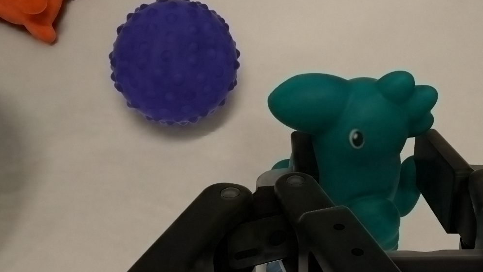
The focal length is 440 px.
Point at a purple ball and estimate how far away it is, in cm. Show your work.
Pixel: (169, 83)
Endpoints: (114, 86), (231, 36)
Span in pixels = √((231 - 114)² + (86 - 36)²) = 127 px
Physical span ≈ 8.1 cm
Distance = focal length · physical span / span in pixels = 440 · 8.1 / 127 = 28.1 cm
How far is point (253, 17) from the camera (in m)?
0.38
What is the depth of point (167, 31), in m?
0.26
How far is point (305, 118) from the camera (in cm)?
14.6
